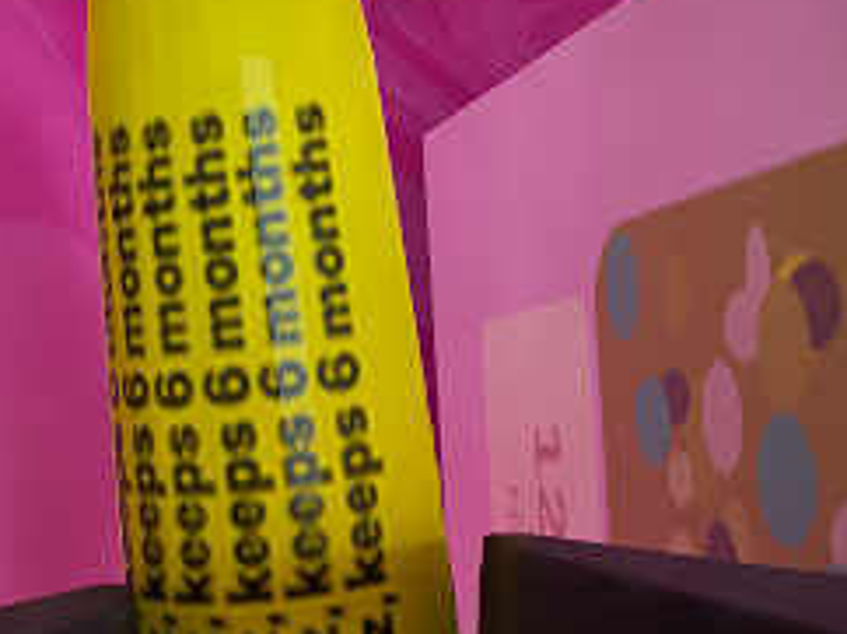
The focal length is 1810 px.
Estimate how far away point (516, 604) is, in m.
0.07
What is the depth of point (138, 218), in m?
0.08
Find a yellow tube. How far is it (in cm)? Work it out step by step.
Location: (337, 569)
Endpoints: (123, 550), (443, 518)
Size in pixels = sqrt((443 - 123)^2 + (550 - 518)^2) = 322 px
Actual size: about 1.5 cm
Distance from the camera = focal length * actual size / size in pixels = 1810 * 1.5 / 322 = 8.4 cm
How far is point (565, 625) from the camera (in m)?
0.06
